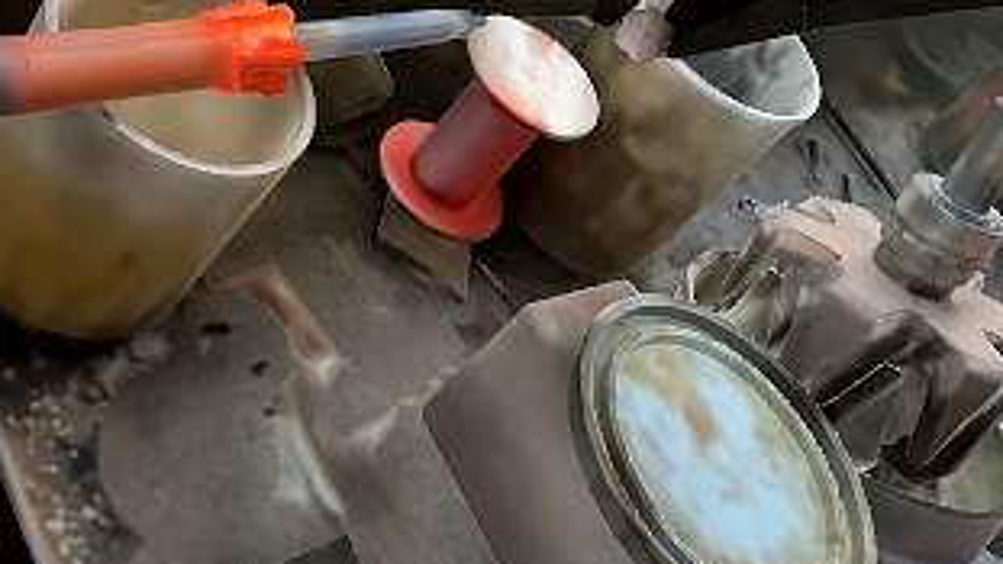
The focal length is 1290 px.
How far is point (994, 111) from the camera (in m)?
0.414
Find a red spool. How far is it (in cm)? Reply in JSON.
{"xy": [562, 107], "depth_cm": 45.3}
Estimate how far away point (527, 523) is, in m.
0.326
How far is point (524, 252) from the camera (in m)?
0.507
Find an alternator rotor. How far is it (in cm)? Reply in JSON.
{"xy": [894, 298], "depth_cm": 41.8}
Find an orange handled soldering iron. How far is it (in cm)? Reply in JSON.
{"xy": [220, 46], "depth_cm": 33.2}
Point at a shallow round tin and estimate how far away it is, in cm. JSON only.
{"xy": [643, 398], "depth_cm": 30.8}
